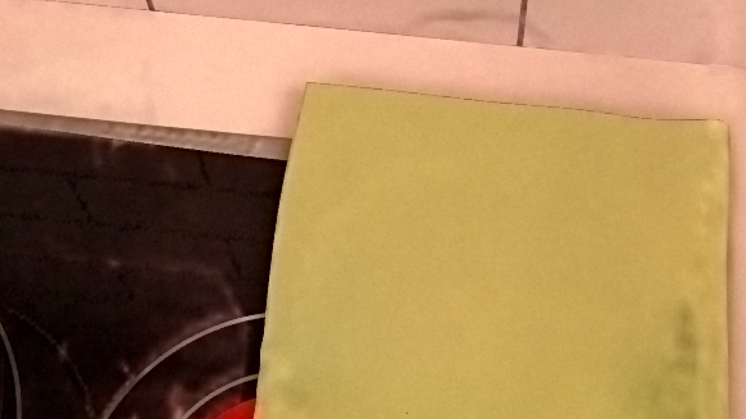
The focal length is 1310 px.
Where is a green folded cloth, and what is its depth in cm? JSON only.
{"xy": [418, 232], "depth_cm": 31.2}
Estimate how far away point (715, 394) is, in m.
0.296
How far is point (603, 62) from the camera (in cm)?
34.6
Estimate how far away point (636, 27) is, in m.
0.335
